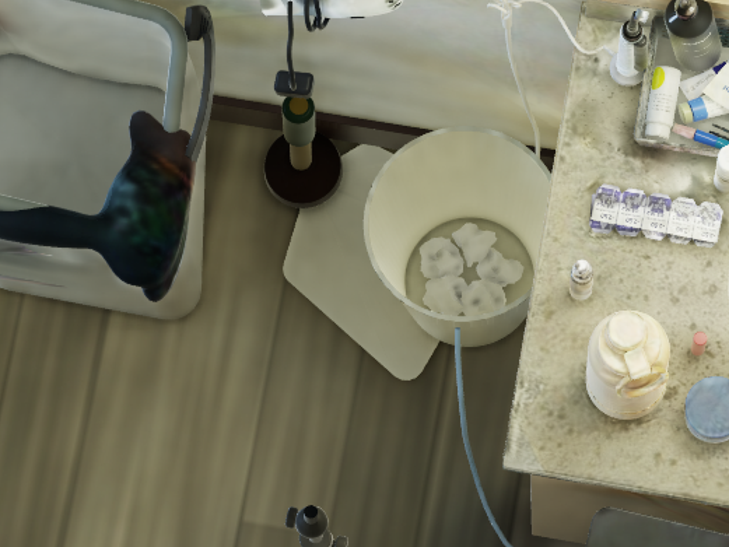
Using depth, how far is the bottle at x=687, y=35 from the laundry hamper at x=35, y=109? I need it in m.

That's roughly 1.10 metres.

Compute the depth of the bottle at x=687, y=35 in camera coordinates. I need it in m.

The depth is 3.81 metres.

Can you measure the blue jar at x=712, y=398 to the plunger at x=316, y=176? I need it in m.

Best guess: 1.09 metres.

